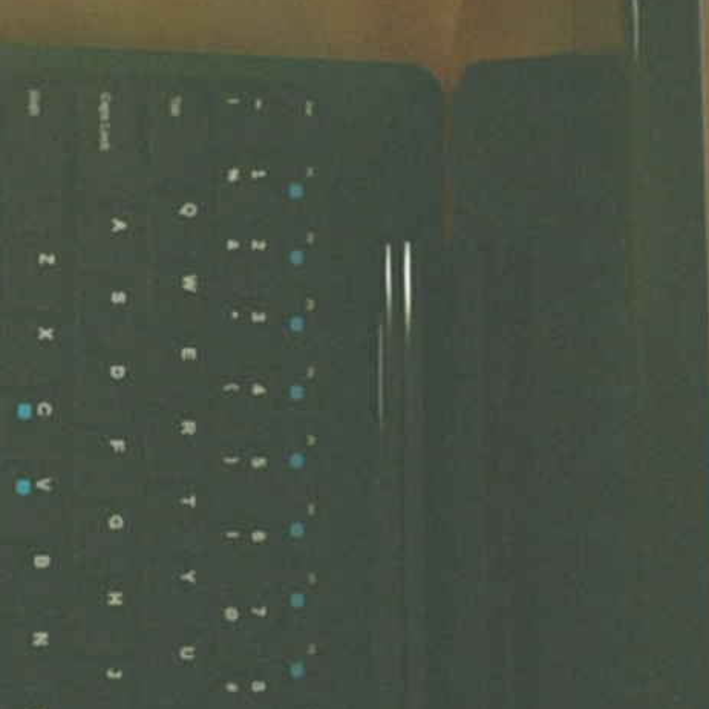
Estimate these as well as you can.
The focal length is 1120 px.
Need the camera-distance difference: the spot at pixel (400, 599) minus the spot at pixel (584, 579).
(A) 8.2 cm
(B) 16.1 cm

(B) 16.1 cm

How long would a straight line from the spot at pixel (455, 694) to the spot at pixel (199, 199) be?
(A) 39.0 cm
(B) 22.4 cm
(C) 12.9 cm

(C) 12.9 cm

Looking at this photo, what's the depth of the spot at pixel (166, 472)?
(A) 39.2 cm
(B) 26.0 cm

(B) 26.0 cm

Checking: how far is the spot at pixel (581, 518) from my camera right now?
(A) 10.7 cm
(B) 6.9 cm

(A) 10.7 cm

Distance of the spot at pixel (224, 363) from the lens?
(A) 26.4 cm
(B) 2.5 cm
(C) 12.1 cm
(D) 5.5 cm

(A) 26.4 cm

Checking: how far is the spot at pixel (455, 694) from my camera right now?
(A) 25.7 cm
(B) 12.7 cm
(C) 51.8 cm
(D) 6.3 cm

(A) 25.7 cm

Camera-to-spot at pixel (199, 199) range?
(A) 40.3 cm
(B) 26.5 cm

(B) 26.5 cm

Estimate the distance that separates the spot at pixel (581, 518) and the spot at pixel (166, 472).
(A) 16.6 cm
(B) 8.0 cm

(A) 16.6 cm

